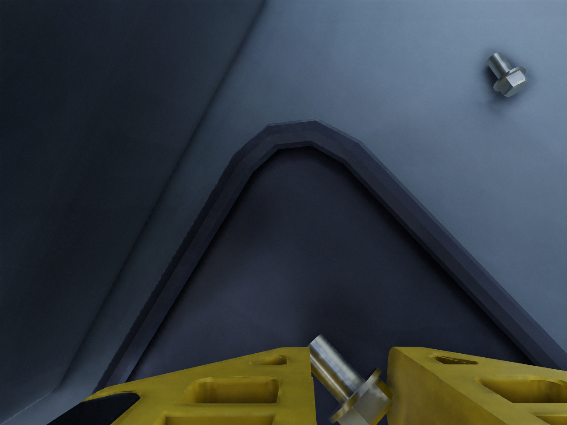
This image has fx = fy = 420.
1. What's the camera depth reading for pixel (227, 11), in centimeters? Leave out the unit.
16.7
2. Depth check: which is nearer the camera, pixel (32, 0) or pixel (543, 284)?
pixel (32, 0)
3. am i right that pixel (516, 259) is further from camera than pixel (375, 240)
yes
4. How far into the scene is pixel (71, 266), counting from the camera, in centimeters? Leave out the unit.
17.1
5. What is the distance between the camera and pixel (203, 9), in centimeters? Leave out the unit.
15.2
